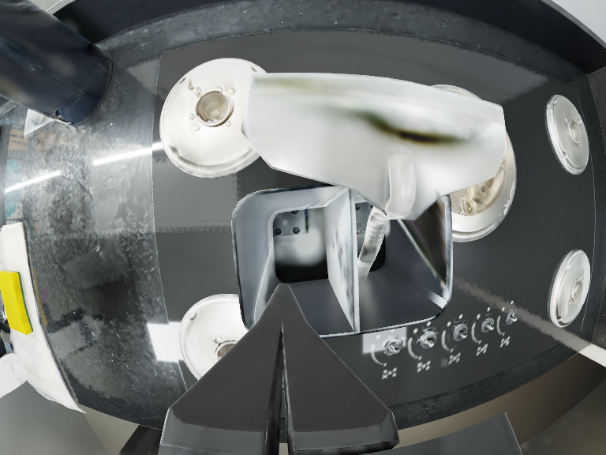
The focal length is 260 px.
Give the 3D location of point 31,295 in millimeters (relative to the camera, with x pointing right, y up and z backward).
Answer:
(-446, -112, -253)

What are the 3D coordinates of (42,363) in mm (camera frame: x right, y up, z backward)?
(-476, -249, -257)

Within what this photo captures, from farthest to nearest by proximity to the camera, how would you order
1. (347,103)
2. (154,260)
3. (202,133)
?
(154,260) → (202,133) → (347,103)

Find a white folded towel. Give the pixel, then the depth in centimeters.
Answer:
[16, 258], 24.8 centimeters

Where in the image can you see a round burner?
(574,269)

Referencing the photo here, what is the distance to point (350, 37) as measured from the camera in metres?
0.237

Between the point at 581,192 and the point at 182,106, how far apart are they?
1.912ft

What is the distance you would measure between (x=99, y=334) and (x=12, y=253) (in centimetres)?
24.5

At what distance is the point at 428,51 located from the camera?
0.238m

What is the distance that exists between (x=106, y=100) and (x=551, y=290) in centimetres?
68.0

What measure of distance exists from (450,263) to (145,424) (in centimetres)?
45.6

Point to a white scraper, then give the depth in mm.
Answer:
(301, 135), 116 mm

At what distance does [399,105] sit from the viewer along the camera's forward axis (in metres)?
0.116

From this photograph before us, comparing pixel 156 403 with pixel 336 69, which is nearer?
pixel 336 69

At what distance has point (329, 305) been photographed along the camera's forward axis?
0.177 meters

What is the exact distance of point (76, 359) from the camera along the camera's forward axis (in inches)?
10.41

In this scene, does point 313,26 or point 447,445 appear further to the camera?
point 313,26

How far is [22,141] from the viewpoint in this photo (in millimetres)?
241

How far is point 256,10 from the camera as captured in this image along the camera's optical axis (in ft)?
0.780

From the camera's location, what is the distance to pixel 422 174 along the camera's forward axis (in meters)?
0.121
